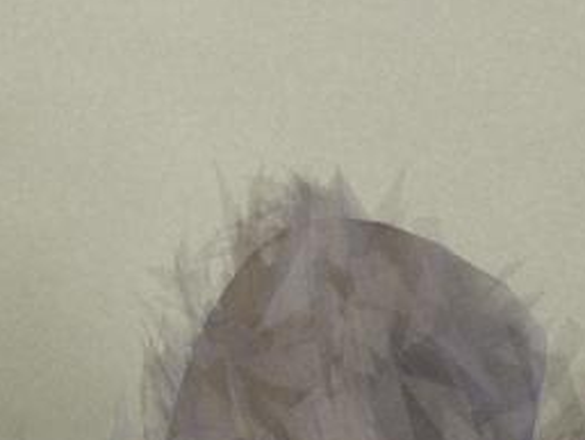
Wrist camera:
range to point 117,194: 0.30 metres
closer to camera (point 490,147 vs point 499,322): point 499,322
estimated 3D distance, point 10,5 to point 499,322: 0.18 metres
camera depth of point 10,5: 0.32 metres
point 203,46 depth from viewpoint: 0.32 metres
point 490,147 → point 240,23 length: 0.05 metres
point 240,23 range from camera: 0.33 metres
